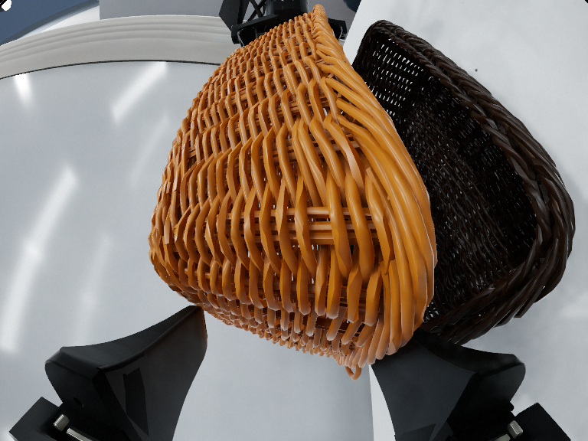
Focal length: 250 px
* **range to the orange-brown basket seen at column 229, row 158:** 83 millimeters
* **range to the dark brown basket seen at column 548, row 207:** 56 millimeters
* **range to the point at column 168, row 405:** 63 millimeters
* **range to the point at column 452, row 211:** 197 millimeters
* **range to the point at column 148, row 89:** 600 millimeters
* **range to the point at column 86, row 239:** 325 millimeters
